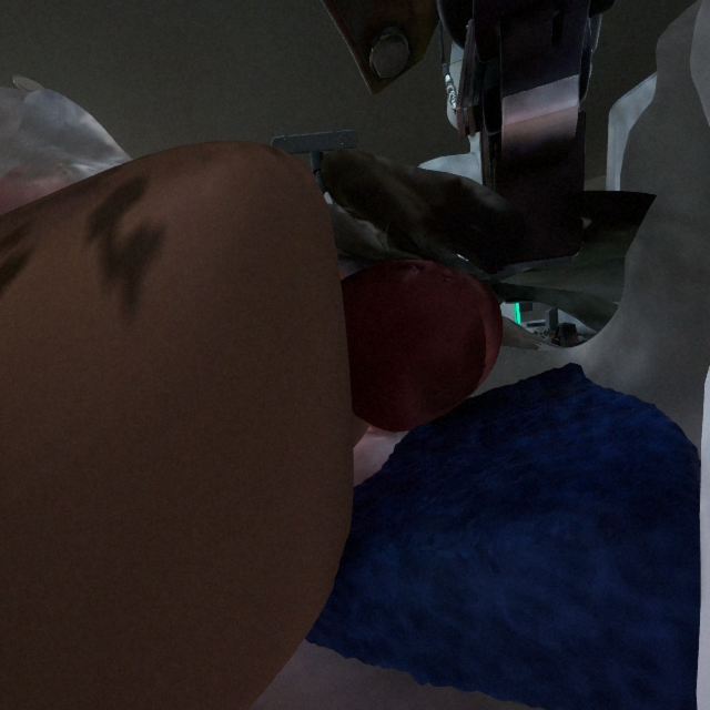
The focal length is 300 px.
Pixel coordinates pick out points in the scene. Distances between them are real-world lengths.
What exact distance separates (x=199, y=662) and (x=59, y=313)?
3.2 centimetres

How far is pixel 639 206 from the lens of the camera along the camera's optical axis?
7.1cm

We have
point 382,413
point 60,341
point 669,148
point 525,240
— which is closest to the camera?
point 60,341

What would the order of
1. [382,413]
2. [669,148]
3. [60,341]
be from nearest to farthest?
1. [60,341]
2. [669,148]
3. [382,413]

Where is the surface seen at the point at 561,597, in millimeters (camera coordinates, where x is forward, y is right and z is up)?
(30, 20, -24)

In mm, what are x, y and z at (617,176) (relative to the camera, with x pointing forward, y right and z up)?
(158, 136, 92)

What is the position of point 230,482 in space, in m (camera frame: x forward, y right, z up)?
(0.027, -0.011, -0.011)

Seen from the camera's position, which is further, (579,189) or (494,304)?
(494,304)

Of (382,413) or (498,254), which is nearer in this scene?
(498,254)

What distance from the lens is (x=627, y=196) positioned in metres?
0.069

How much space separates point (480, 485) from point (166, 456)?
0.042 metres

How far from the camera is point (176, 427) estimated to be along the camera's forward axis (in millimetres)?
24

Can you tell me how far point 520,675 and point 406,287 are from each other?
8.3cm

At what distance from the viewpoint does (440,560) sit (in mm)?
37

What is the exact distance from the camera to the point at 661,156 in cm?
6.5

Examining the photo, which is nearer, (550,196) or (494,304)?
(550,196)

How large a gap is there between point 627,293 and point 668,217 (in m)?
0.027

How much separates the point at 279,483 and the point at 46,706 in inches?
0.76

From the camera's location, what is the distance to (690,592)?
2.6 cm

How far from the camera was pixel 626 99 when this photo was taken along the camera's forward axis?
151mm

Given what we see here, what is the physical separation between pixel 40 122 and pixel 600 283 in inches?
9.11

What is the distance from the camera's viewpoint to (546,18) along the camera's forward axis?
6.4 centimetres

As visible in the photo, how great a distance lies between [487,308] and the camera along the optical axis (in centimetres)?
9.8
